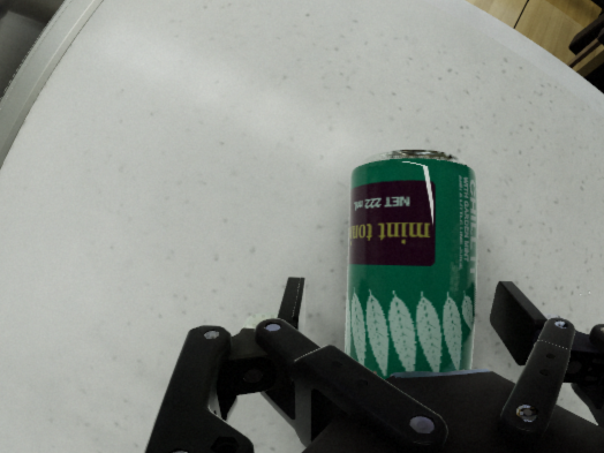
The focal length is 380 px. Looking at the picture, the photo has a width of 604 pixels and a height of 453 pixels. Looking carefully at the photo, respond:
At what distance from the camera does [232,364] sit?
10.6 centimetres

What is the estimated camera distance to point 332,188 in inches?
7.72

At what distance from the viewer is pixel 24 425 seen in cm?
19.6

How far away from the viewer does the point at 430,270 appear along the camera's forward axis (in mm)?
132

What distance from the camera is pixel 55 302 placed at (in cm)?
20.2

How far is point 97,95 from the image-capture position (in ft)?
0.701

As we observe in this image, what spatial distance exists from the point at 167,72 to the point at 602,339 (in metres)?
0.256

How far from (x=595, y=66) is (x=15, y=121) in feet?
2.277

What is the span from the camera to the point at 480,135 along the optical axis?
7.61 inches

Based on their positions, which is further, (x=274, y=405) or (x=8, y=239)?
(x=8, y=239)

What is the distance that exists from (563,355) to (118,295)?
214 mm

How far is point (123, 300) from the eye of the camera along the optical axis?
0.198 metres

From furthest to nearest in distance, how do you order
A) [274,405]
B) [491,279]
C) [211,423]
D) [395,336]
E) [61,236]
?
[61,236] > [491,279] > [395,336] > [274,405] > [211,423]

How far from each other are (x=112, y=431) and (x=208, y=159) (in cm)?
17.7

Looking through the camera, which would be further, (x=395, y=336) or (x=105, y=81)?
(x=105, y=81)

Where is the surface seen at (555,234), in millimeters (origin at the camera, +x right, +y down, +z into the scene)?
(146, 4, 184)

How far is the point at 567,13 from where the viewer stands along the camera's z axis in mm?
1076

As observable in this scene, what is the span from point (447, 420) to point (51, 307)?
0.232 m

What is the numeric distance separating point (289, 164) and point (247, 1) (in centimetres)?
11.6

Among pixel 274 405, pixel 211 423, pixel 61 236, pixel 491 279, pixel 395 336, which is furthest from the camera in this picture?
pixel 61 236

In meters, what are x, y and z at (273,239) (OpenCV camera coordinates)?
(-0.015, 0.007, 0.196)

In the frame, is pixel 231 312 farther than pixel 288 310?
Yes

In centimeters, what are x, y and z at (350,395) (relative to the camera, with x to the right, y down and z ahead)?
(1.1, 3.8, 7.9)
